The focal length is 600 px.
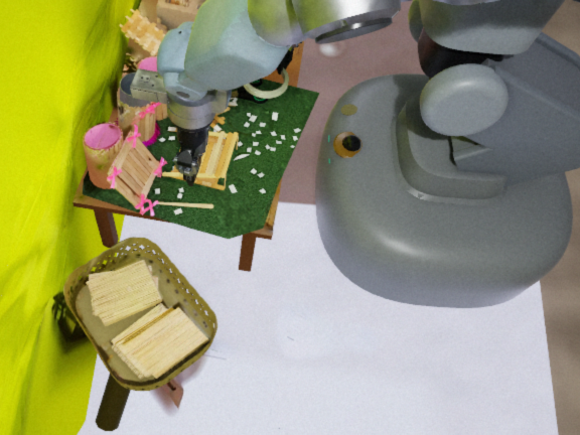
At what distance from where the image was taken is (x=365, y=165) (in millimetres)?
1290

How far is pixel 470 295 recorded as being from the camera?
4.241 feet

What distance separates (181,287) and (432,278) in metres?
0.509

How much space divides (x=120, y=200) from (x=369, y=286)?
573 millimetres

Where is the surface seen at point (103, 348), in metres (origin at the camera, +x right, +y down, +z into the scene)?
(-0.330, 0.232, 1.044)

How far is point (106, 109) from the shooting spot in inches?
45.76

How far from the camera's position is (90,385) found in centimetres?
122.4

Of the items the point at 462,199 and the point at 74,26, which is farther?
the point at 462,199

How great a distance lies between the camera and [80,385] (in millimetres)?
1221

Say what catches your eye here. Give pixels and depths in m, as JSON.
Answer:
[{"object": "green grass mat", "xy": [234, 212], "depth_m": 1.121}, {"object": "stick bundles", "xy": [163, 349], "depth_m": 1.027}, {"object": "pink lined stick cup", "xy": [104, 151], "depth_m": 1.017}]

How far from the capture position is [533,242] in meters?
1.250

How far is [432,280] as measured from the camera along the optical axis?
123.7 cm

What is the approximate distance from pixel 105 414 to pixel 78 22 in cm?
73.4

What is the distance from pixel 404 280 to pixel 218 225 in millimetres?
417

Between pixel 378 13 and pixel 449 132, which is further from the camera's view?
pixel 449 132

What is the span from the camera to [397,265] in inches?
48.20

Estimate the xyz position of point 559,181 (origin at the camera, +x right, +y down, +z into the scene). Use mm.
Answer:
(596, -79, 1344)

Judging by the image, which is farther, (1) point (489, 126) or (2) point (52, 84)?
(1) point (489, 126)
